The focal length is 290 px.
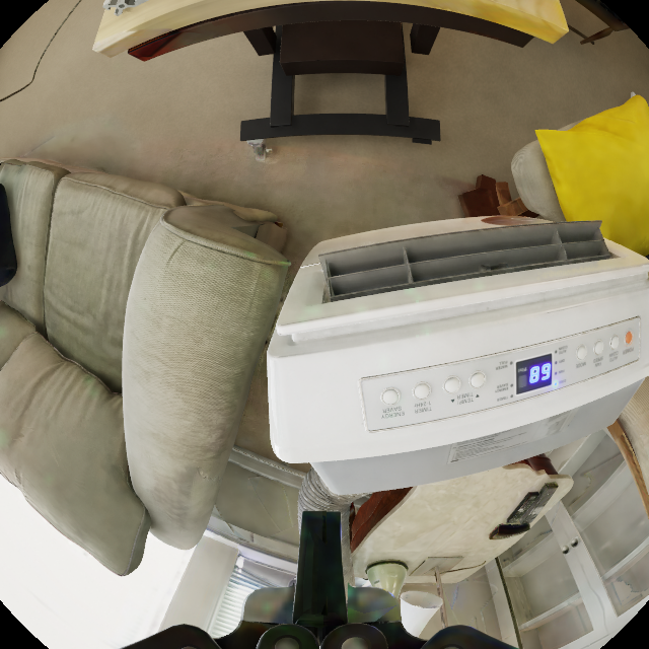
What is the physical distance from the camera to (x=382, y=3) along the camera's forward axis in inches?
7.51

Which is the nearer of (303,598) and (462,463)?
(303,598)

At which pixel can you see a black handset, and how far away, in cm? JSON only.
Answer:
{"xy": [500, 530], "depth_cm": 61.5}

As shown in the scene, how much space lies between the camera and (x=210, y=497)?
1.871ft

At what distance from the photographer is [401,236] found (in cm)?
43.1

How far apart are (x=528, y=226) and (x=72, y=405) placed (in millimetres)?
1051

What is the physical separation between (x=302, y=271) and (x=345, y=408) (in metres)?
0.191

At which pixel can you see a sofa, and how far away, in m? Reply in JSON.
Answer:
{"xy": [174, 374], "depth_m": 0.387}

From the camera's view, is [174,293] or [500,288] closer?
[500,288]

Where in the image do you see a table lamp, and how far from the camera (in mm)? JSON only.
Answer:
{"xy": [445, 562], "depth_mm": 701}

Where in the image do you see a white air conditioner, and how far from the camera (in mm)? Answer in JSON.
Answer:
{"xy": [553, 345], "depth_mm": 200}

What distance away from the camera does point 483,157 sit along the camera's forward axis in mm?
841

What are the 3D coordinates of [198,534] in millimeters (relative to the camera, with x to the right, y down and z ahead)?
(-363, 605, 638)

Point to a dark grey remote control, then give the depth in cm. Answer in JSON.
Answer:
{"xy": [550, 487], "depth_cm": 55.0}

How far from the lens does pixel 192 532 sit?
605 mm

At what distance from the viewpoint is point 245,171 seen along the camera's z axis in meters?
0.945

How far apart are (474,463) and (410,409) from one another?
150 millimetres

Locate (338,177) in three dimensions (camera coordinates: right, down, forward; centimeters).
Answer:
(4.7, -50.7, 92.8)

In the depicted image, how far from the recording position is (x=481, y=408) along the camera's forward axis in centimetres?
21.5

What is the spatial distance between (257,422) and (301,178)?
3.454ft

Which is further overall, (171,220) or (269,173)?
(269,173)

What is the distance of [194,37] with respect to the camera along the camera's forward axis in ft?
0.774
